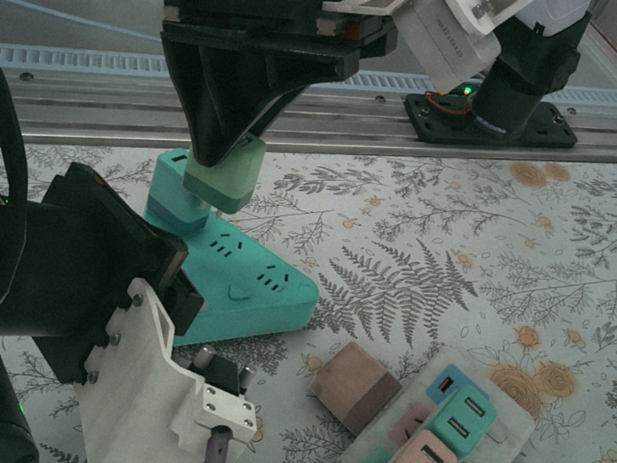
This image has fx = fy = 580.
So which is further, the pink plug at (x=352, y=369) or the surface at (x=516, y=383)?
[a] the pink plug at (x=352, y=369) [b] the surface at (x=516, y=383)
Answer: b
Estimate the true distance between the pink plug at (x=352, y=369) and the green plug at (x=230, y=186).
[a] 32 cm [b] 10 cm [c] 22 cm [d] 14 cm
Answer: d
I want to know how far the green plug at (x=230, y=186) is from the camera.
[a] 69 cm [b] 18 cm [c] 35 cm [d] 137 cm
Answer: c
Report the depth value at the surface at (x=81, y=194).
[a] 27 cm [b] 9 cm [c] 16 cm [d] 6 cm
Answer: a
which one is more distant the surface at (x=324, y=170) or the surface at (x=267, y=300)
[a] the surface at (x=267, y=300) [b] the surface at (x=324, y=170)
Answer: b
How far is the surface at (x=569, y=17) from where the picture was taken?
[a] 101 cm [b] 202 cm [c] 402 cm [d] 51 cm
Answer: d
